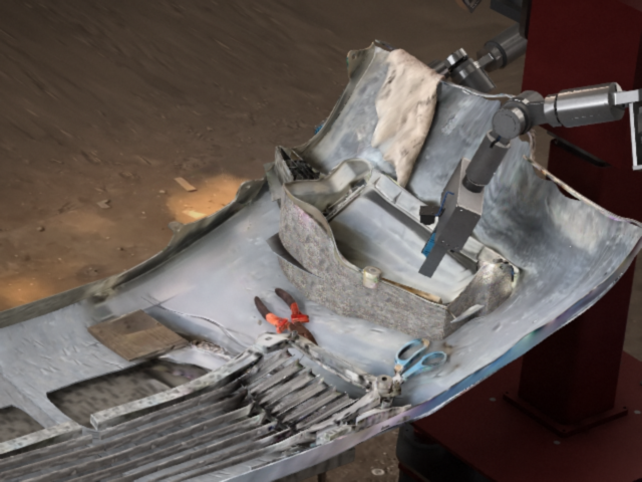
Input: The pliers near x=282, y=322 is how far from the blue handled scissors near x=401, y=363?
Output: 0.24 meters
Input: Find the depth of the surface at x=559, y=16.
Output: 3.98 meters
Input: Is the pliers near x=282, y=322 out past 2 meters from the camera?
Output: Yep
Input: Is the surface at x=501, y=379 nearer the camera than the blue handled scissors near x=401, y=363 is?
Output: Nope
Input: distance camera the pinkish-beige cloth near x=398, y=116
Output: 4.08 meters
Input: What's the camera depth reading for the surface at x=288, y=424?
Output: 3.68 meters
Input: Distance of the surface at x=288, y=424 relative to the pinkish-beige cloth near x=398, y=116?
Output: 0.68 meters
